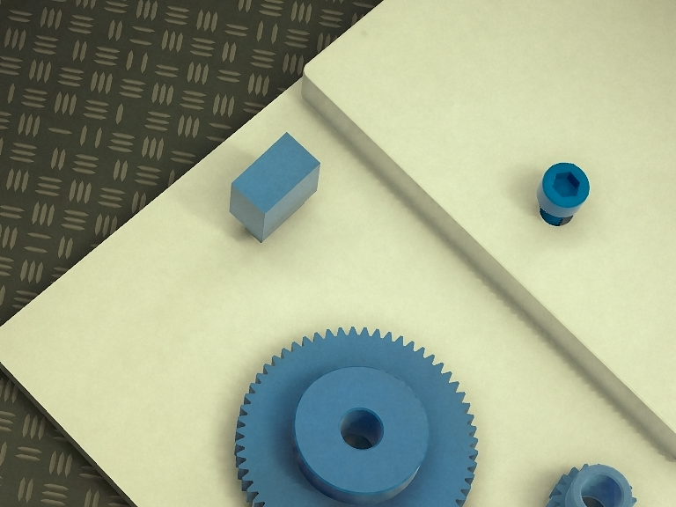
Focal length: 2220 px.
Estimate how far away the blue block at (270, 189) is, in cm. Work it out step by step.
Real size ≈ 2.7 cm
Endpoints: (238, 220), (310, 153)
Apparent size = √((310 − 238)² + (220 − 153)²) = 98 px
Distance = focal length × real size ÷ apparent size = 2220 × 2.7 ÷ 98 = 61.2 cm
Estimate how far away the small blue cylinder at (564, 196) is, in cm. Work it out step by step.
Real size ≈ 1.3 cm
Endpoints: (540, 180), (580, 207)
Apparent size = √((580 − 540)² + (207 − 180)²) = 48 px
Distance = focal length × real size ÷ apparent size = 2220 × 1.3 ÷ 48 = 60.1 cm
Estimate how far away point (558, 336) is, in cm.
58.8
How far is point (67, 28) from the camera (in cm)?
62.6
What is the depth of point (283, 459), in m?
0.564
